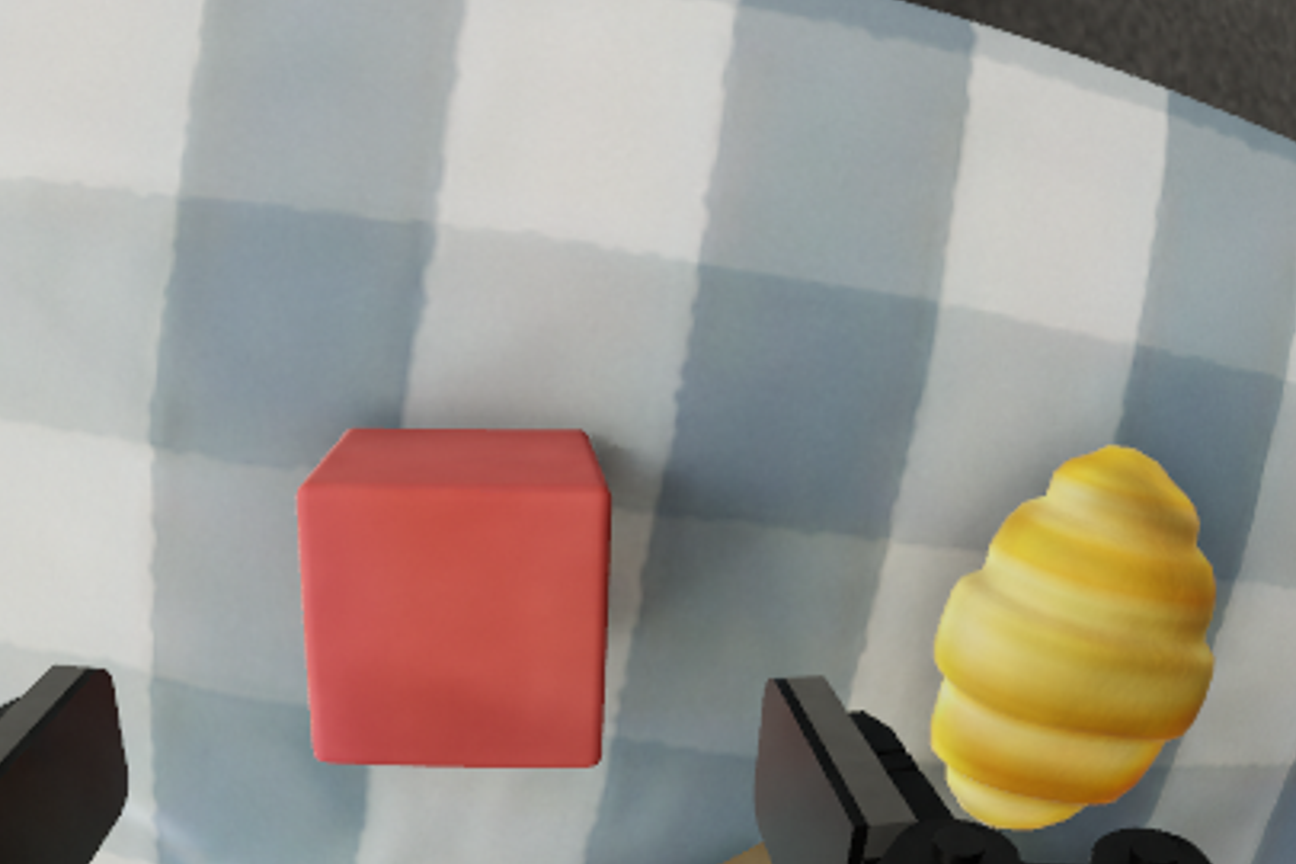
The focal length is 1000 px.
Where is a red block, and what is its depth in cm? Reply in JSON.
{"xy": [497, 600], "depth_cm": 15.6}
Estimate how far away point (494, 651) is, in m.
0.158
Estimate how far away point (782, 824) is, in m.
0.109
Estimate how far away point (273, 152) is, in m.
0.193
